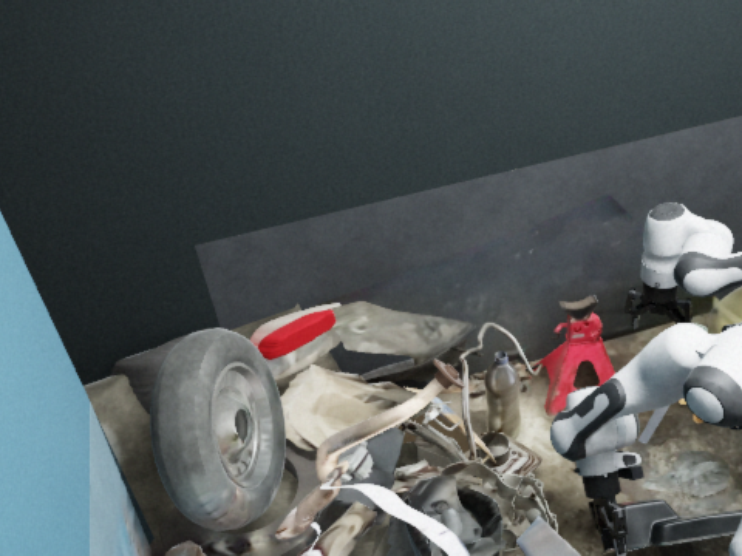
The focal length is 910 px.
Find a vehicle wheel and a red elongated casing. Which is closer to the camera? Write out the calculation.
Vehicle wheel: at (214, 406), depth ≈ 167.6 cm
Red elongated casing: at (297, 332), depth ≈ 193.4 cm
Comparison: 167.6 < 193.4
Closer: vehicle wheel
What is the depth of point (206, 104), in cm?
172.2
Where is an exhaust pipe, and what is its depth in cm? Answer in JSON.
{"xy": [323, 496], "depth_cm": 166.3}
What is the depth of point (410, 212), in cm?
201.7
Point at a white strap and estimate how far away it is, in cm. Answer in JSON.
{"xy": [422, 521], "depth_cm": 157.9}
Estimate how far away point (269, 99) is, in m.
1.75
